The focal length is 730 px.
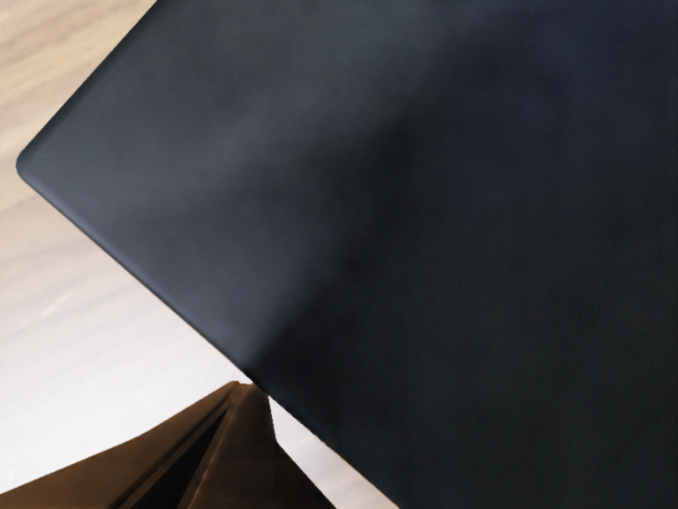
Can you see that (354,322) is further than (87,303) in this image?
No

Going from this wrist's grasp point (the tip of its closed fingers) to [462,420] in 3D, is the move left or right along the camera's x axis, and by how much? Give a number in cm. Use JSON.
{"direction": "right", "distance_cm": 3.2}

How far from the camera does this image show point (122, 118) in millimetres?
97

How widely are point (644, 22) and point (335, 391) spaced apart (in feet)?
0.216

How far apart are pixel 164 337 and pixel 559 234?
12.5 centimetres

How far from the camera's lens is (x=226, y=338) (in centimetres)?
9.8

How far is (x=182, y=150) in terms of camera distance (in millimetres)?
97

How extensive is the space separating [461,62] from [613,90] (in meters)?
0.021

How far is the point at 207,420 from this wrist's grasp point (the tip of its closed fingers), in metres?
0.031

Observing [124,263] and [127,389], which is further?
[127,389]

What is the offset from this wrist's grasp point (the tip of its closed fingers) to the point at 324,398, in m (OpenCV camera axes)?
(0.013, -0.005, -0.020)

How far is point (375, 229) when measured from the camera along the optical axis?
0.099 meters

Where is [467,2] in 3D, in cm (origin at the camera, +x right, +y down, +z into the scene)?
(1.7, -3.4, 9.9)

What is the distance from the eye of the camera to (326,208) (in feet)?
0.323

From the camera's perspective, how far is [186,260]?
0.321ft

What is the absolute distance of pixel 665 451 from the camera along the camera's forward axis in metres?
0.101

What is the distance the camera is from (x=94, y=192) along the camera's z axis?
3.82 inches

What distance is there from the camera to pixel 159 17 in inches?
3.82

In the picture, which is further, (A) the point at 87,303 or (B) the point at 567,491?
(A) the point at 87,303

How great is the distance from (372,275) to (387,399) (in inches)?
0.67

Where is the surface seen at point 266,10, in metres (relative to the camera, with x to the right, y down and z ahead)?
(-0.010, -0.033, 0.098)

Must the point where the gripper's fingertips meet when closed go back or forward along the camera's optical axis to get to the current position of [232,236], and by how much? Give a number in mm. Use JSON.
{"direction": "back", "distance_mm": 21}

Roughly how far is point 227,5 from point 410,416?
0.061m

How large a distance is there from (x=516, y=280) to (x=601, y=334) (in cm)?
1.4

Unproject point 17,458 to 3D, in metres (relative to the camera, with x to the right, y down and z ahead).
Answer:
(-0.085, 0.054, 0.193)
